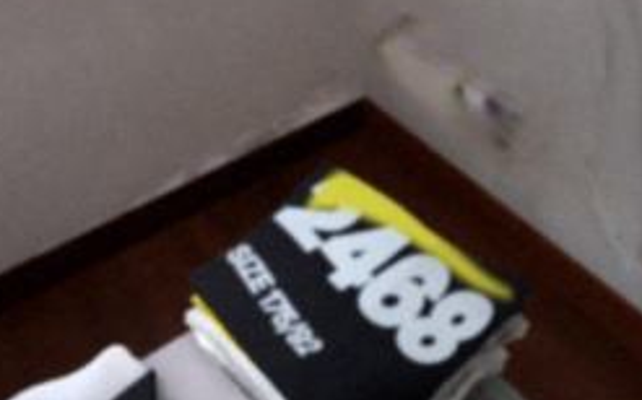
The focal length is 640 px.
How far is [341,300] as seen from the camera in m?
0.391

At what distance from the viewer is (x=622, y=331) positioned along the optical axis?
119.8cm

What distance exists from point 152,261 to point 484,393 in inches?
46.86

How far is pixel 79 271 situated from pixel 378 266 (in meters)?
1.229

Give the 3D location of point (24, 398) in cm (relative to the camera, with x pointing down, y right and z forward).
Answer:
(12.7, -19.2, 43.0)

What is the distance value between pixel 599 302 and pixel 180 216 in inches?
36.27

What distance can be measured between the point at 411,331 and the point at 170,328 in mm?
1061

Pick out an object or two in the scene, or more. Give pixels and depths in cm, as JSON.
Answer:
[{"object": "folded black shirt", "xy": [370, 359], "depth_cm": 36.6}, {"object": "folded garment", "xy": [487, 364], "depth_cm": 38.4}]

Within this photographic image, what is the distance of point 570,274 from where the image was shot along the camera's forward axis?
1.248 meters

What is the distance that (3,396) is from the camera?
4.217 ft

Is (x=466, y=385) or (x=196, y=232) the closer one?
(x=466, y=385)

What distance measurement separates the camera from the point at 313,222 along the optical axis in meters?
0.436

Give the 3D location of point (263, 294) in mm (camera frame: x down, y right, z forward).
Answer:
(58, -36, 408)

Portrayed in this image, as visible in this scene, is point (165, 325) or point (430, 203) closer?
point (165, 325)

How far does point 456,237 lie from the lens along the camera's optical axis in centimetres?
143.2

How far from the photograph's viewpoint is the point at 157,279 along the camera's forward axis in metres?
1.443

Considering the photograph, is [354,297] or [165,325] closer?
[354,297]

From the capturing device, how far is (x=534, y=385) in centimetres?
118.4
